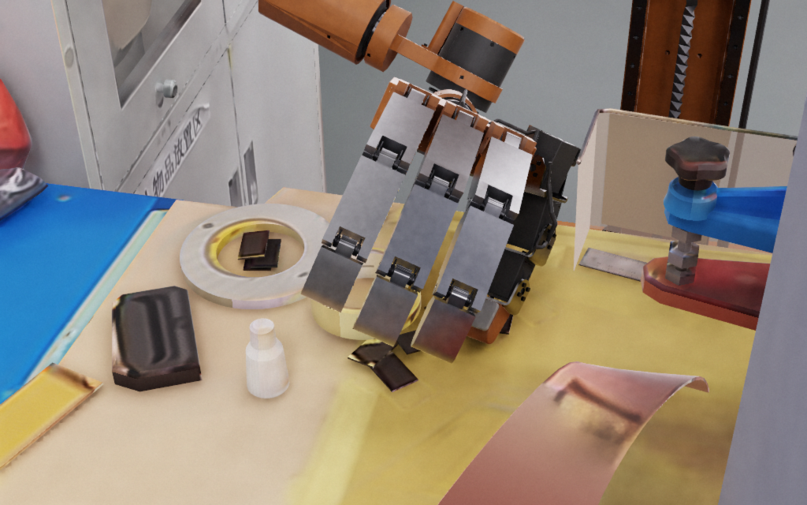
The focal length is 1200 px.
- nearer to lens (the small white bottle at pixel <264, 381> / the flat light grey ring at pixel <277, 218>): small white bottle
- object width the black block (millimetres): 63
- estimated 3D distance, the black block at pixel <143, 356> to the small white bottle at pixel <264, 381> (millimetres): 99
